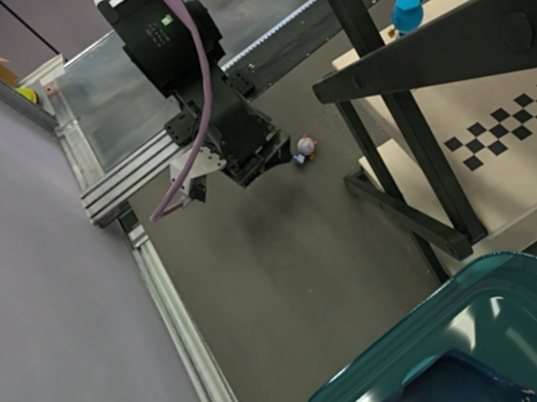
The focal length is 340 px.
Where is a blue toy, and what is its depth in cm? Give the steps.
Pixel: (406, 4)
Opposite edges: (391, 13), (422, 19)
Apparent span = √((422 - 391)² + (19 - 13)²) = 32 px
Real span ≈ 3.1 cm
Depth = focal length × real span / apparent span = 340 × 3.1 / 32 = 32.9 cm
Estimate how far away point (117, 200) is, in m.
0.67
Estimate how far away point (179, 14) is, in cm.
29.0
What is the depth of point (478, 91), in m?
0.32
